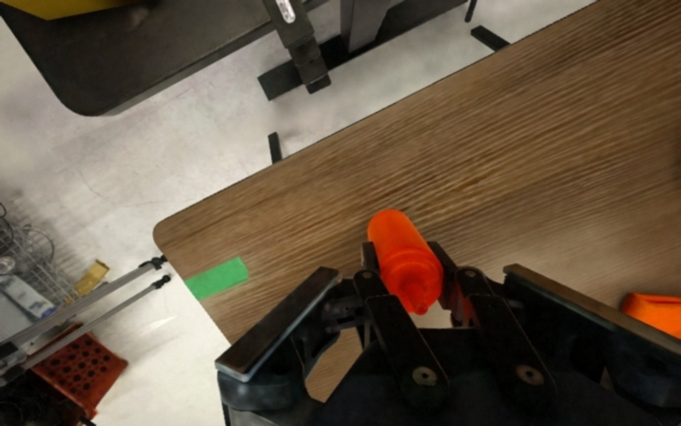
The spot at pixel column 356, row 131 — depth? The depth is 8.9 inches.
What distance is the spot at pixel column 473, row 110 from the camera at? It's about 8.7 inches away.
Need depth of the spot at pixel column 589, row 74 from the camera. Roughly 8.4 inches.
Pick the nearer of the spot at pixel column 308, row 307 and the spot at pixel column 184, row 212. The spot at pixel column 308, row 307.
